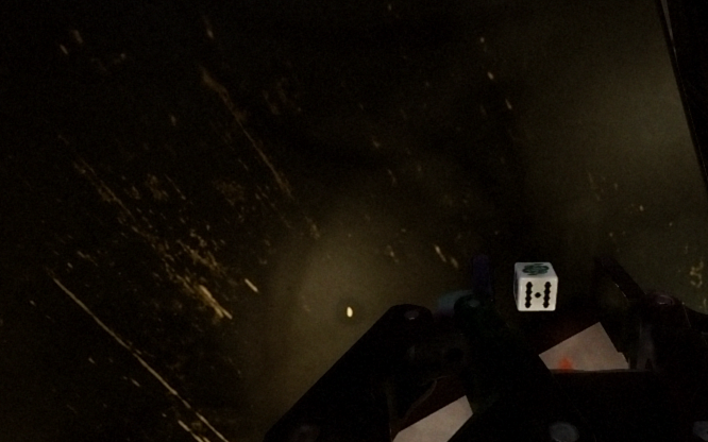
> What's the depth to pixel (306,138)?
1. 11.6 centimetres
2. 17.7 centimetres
2
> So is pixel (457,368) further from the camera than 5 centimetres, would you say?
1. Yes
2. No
1
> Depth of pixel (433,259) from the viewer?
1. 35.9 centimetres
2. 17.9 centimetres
2
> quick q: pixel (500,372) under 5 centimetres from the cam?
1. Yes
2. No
2
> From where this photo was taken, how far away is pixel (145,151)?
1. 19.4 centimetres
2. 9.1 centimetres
1
